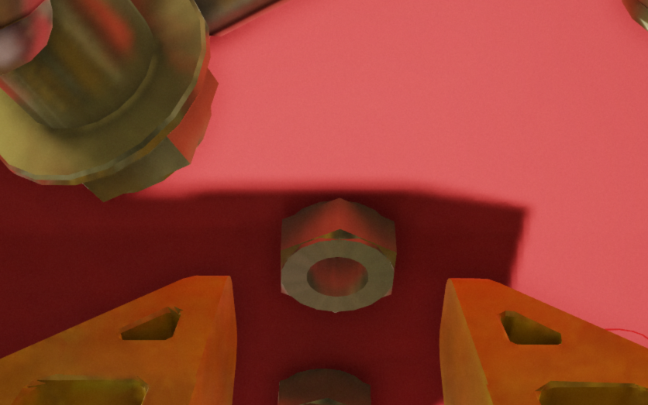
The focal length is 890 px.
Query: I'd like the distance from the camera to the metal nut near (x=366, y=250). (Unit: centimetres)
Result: ~10.2 cm
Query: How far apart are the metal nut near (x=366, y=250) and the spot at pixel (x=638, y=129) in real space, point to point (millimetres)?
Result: ~33 mm
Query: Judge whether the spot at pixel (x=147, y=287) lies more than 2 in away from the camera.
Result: Yes
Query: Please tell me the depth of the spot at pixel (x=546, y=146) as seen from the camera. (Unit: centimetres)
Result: ~9.9 cm
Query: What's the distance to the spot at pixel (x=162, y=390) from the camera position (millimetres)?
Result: ~78 mm
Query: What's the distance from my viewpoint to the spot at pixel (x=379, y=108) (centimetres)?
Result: ~9.5 cm
